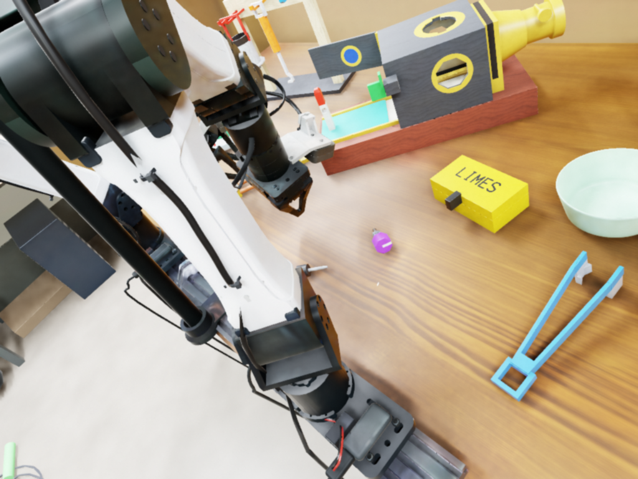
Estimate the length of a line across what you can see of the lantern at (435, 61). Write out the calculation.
Real span: about 21.3 cm
Edges: (421, 13), (458, 137)
Apparent span = sqrt((458 - 421)^2 + (137 - 13)^2) = 129 px
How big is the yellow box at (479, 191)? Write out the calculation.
Real span: about 12.5 cm
Edges: (439, 171), (520, 213)
Apparent span = sqrt((520 - 439)^2 + (213 - 171)^2) = 91 px
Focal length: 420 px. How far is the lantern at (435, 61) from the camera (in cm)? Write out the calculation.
Depth = focal length * real span / apparent span = 420 * 21.3 / 129 = 69.3 cm
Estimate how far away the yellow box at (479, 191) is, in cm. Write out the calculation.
Depth = focal length * real span / apparent span = 420 * 12.5 / 91 = 57.7 cm
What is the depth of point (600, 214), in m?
0.516
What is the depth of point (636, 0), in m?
0.676
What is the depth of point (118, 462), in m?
1.461
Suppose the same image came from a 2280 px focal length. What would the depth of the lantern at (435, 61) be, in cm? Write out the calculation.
Depth = focal length * real span / apparent span = 2280 * 21.3 / 129 = 376.5 cm
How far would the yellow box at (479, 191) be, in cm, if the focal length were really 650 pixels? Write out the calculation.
Depth = focal length * real span / apparent span = 650 * 12.5 / 91 = 89.3 cm
